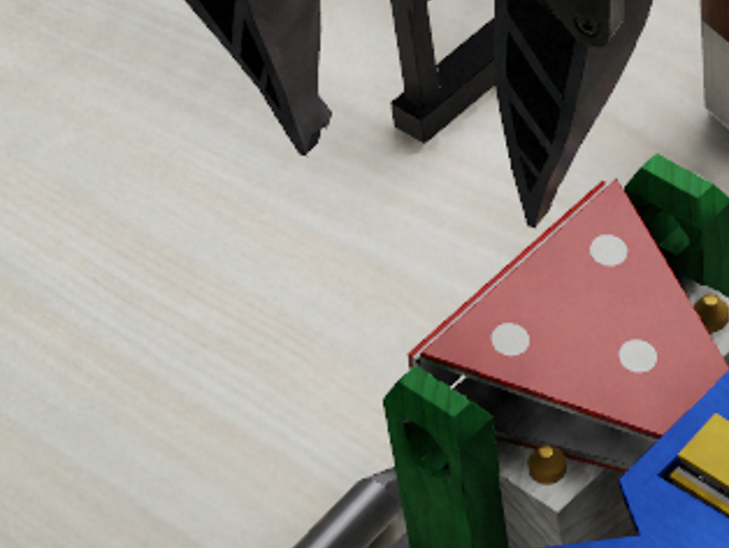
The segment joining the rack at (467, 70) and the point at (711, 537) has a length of 19 centimeters.
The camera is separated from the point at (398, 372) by 59 centimeters.
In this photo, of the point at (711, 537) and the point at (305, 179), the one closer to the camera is the point at (711, 537).
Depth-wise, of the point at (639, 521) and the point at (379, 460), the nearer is the point at (639, 521).
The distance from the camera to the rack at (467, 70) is 64 centimeters.
